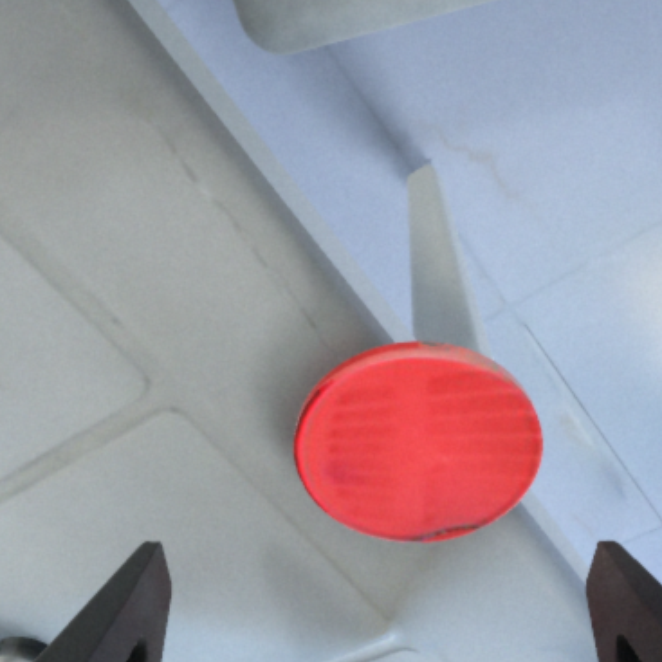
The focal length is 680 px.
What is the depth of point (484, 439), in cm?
13.5
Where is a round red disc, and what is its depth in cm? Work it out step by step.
Location: (412, 437)
Edges: (294, 441), (542, 441)
Apparent span = 542 - 294 = 248 px
True span ≈ 5.0 cm
Depth = focal length × true span / apparent span = 680 × 5.0 / 248 = 13.7 cm
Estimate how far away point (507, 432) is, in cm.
13.3
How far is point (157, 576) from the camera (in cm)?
11.7
